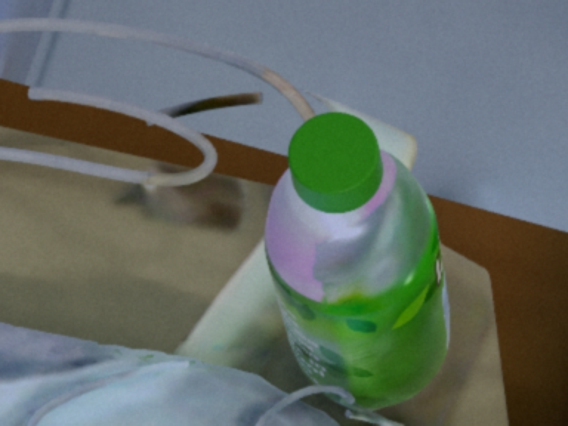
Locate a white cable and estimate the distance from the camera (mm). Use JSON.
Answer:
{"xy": [201, 51], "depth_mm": 1177}

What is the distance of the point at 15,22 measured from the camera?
1203 mm

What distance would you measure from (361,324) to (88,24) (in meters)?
0.219

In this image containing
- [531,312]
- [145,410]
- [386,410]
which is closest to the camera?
[145,410]

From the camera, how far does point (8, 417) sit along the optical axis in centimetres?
106.4

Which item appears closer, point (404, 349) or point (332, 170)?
point (332, 170)

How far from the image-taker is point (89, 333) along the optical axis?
1.142m

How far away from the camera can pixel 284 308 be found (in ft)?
3.510

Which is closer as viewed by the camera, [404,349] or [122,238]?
[404,349]

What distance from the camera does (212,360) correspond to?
1140mm

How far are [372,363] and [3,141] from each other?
0.632 ft

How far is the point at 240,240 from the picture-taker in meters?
1.162

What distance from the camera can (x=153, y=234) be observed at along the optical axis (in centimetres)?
116.1

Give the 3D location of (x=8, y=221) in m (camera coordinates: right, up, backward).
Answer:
(-0.110, -0.003, -1.159)

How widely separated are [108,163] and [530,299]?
0.666 feet

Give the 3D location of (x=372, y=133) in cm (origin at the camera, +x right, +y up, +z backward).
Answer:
(3.0, 2.7, -99.3)

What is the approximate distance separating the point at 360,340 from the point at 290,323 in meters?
0.031

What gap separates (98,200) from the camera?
1.165 metres
